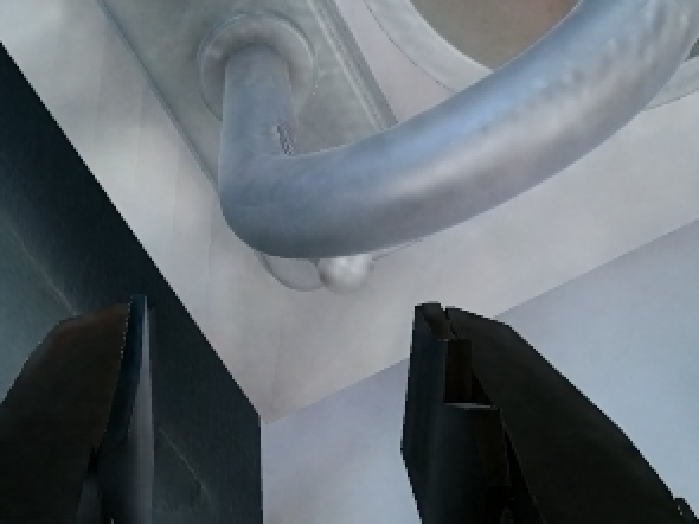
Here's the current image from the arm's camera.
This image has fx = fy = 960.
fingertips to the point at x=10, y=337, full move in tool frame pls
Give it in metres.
left 0.086 m, down 0.097 m, forward 0.182 m
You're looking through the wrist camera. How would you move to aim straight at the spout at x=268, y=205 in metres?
left 0.001 m, up 0.008 m
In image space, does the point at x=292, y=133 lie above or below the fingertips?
above
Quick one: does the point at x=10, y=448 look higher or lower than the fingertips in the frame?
lower
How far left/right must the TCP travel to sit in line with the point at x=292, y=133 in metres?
right 0.006 m
